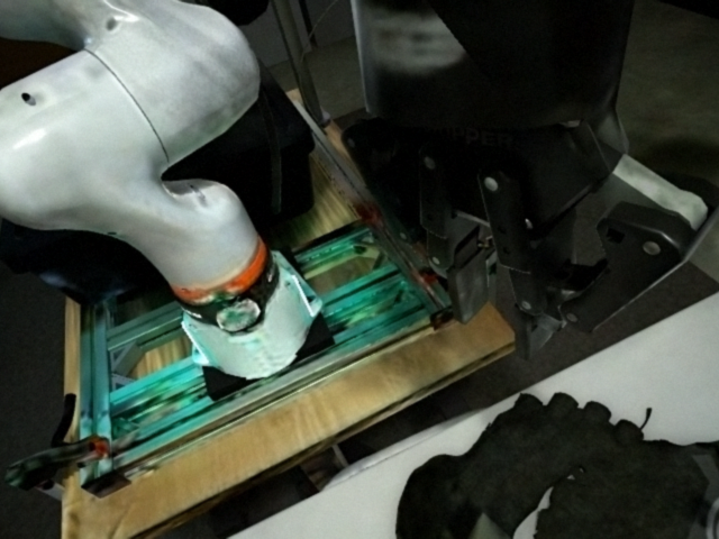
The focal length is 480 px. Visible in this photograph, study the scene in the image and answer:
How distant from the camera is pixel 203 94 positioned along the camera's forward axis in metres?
0.405

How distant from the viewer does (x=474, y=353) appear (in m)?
0.637

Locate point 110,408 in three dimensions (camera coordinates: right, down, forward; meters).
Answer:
(-0.328, 0.183, 0.646)

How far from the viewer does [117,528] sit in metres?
0.577

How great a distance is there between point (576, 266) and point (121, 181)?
34.9 centimetres

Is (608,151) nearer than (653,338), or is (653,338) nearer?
(608,151)

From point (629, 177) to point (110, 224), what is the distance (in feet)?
1.306

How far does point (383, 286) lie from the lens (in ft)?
2.271

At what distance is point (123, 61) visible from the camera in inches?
14.75

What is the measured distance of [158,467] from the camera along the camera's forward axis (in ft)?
2.030

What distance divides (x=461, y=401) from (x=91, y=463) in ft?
2.990

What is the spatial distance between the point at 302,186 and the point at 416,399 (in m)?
0.385

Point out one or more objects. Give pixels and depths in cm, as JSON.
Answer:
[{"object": "black glove", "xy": [512, 492], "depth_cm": 36.7}]

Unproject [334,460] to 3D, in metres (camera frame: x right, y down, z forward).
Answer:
(-0.034, 0.264, 0.668)

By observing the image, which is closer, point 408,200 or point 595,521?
point 408,200

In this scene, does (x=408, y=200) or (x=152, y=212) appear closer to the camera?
(x=408, y=200)

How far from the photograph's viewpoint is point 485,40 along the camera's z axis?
10.6 centimetres

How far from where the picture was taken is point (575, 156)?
129 millimetres
